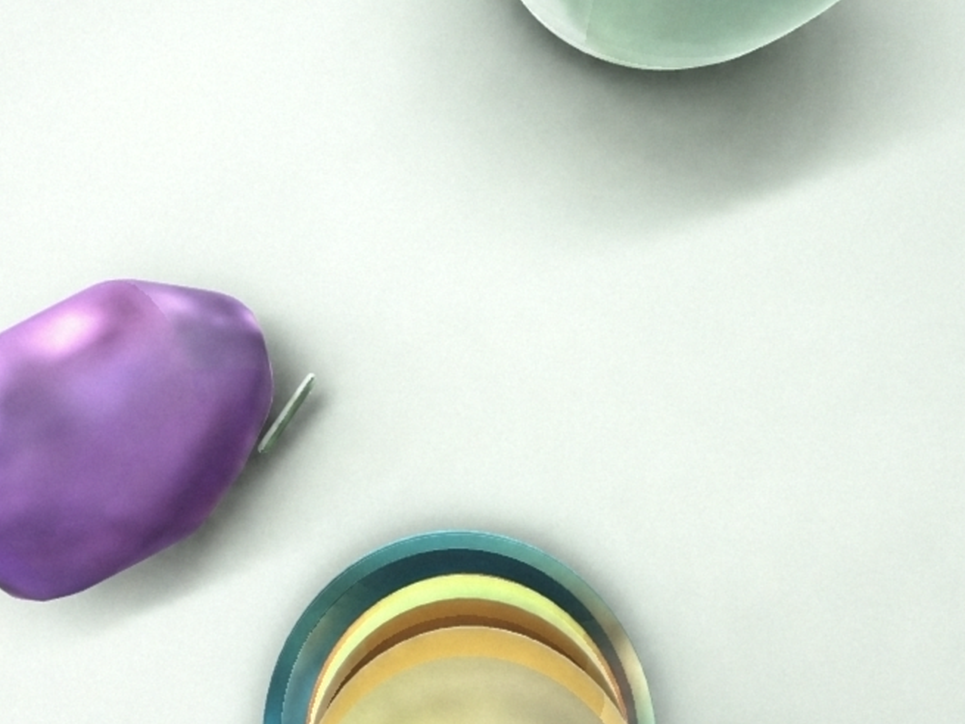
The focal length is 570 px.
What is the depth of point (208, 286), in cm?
18.7
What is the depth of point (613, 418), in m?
0.180
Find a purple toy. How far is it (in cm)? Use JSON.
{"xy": [111, 373], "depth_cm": 12.1}
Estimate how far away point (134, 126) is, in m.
0.201
